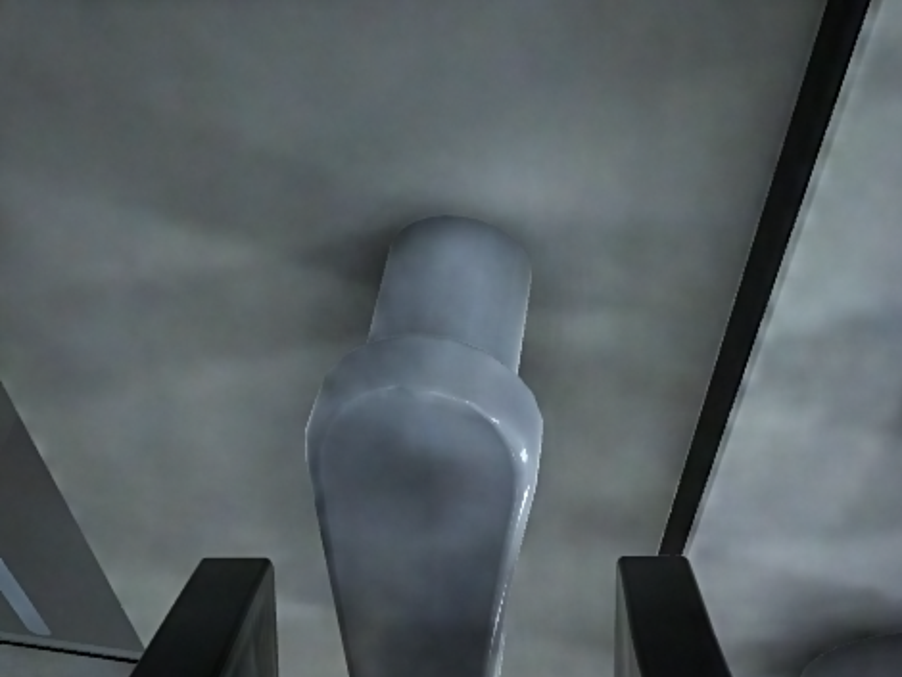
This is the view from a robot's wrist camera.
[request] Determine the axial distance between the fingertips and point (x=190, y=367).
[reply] 13 millimeters
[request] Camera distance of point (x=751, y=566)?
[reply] 141 millimeters
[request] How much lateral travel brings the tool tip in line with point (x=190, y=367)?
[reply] 29 millimeters to the left
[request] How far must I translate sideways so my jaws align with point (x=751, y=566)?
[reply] 36 millimeters to the right
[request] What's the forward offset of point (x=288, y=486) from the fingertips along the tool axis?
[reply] 27 millimeters
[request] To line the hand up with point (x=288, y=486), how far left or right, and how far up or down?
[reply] 21 millimeters to the left and 9 millimeters up
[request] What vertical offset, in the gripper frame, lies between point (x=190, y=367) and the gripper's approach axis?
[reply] 28 millimeters up
